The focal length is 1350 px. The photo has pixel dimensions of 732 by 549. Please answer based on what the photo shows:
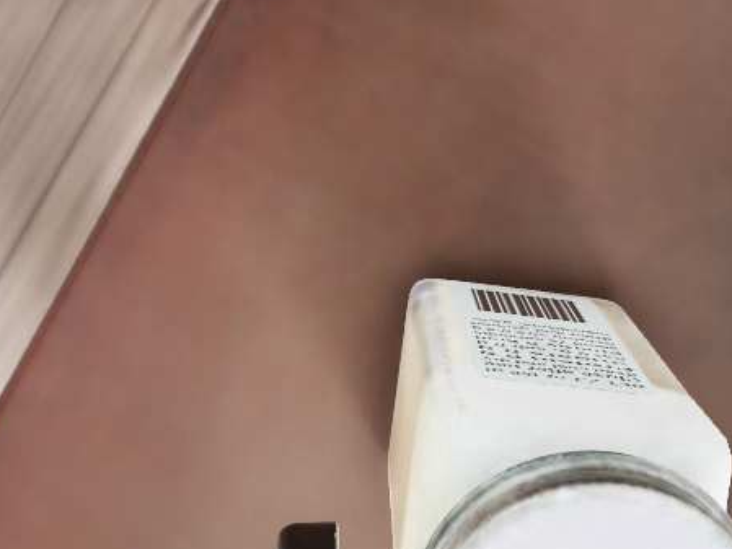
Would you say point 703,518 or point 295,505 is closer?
point 703,518

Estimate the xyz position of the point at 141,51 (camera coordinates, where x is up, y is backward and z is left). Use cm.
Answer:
(16.7, -100.0, 16.8)

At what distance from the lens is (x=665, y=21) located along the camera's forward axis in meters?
0.253

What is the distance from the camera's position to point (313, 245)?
10.27 inches

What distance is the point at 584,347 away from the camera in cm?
22.3

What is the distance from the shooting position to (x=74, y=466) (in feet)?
0.887

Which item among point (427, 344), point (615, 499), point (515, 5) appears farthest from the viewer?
point (515, 5)

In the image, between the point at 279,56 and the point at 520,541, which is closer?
the point at 520,541

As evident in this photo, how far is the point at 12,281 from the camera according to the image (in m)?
1.036

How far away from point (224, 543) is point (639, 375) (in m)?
0.103

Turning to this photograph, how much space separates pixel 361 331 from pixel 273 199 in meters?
0.031

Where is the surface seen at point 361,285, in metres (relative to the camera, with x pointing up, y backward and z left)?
(-0.002, -0.263, 0.001)

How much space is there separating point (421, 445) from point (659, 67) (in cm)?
9.7

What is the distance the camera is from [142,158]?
0.257 meters

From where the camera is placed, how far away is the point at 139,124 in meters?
1.011

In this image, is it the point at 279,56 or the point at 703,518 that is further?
the point at 279,56

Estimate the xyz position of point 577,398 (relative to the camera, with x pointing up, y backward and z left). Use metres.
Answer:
(-0.018, -0.196, -0.030)

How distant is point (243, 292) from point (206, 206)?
0.061 ft

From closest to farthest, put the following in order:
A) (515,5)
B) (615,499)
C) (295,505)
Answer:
(615,499)
(515,5)
(295,505)

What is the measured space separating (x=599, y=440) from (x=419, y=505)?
1.05 inches

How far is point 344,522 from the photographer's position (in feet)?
0.898

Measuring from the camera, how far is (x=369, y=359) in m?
0.266

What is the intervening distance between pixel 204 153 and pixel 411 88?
4.1cm
